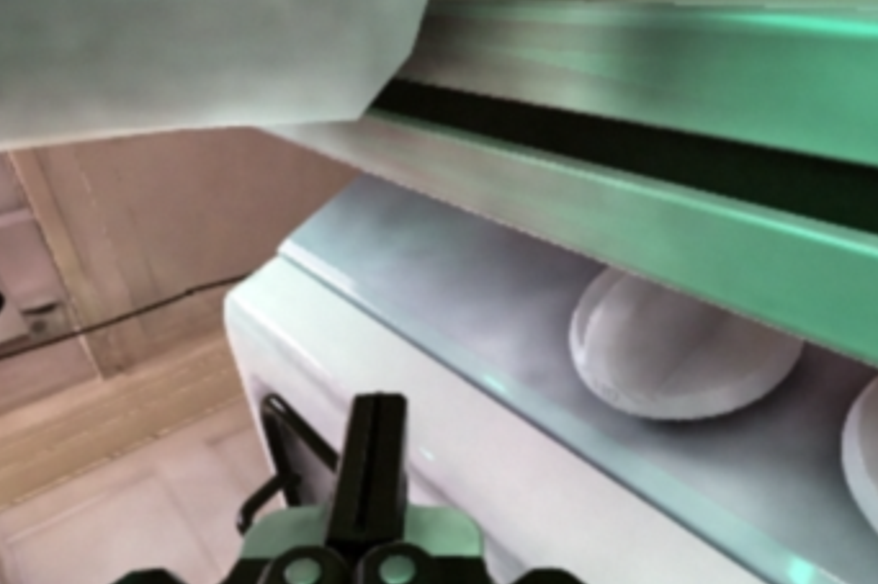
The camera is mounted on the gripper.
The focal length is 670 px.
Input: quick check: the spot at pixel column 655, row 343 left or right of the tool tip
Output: right
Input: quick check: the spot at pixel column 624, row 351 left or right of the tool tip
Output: right
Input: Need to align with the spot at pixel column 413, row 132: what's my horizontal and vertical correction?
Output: 0.3 in to the right, 2.0 in up
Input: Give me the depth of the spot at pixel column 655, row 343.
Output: about 5.8 in
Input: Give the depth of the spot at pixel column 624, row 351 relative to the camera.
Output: about 5.7 in
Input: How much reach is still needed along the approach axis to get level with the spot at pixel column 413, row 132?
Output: about 1.1 in
